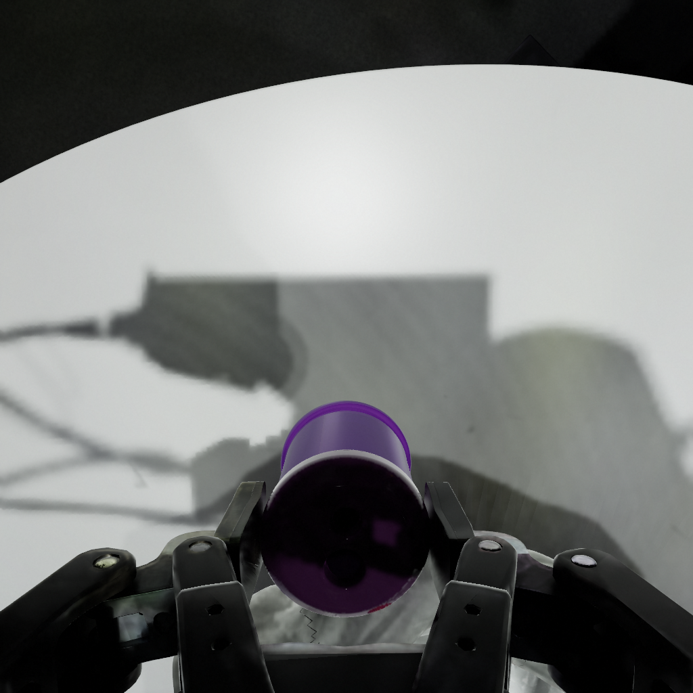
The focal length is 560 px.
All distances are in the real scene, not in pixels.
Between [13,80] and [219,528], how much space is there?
106.7cm

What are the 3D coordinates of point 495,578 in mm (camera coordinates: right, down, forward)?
(29, 46, 110)

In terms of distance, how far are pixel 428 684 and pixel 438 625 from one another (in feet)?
0.044

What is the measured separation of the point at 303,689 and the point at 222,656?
0.014 meters

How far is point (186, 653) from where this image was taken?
84 mm

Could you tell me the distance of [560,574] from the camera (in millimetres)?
115

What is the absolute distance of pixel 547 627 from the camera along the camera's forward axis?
11.7 centimetres

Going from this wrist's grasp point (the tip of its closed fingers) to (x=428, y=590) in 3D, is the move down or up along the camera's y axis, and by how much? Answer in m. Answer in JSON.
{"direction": "down", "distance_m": 0.041}

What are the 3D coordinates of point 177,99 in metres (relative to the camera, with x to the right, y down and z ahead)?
(-0.282, -0.413, 0.934)

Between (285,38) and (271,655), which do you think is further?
(285,38)

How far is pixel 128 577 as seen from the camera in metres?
0.115

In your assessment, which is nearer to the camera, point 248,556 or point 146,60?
point 248,556

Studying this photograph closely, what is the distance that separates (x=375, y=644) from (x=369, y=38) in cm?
99.3

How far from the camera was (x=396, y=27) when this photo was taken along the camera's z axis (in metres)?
0.915

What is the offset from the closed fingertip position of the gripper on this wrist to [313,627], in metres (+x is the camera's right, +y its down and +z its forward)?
(-0.012, 0.056, 0.039)

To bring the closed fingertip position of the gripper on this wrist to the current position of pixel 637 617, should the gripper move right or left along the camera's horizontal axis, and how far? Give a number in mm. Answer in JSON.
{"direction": "right", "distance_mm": 52}

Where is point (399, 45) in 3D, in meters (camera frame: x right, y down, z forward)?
(0.087, -0.495, 0.919)

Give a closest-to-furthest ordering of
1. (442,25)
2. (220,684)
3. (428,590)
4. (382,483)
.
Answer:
(220,684), (382,483), (428,590), (442,25)

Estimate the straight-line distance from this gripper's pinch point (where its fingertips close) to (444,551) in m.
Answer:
0.042

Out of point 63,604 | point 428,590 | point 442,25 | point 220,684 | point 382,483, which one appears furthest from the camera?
point 442,25

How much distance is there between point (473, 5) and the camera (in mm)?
909

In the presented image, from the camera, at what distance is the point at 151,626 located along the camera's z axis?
116mm

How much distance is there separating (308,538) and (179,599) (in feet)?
0.164

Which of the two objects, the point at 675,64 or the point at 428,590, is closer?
the point at 428,590

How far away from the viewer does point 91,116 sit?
938mm

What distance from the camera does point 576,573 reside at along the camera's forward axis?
11.2cm

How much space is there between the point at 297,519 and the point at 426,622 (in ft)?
0.305
